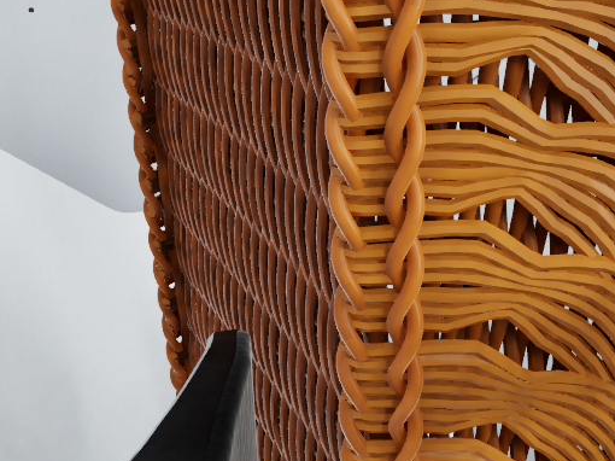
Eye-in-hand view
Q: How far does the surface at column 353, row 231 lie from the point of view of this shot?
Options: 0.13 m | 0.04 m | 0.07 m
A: 0.13 m
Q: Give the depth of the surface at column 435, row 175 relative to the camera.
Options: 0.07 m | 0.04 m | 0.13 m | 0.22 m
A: 0.13 m
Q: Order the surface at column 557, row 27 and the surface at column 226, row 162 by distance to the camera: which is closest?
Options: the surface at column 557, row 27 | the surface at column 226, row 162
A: the surface at column 557, row 27
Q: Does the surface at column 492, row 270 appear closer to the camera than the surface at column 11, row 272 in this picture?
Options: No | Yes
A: Yes
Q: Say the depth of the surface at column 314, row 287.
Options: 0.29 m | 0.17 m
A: 0.17 m
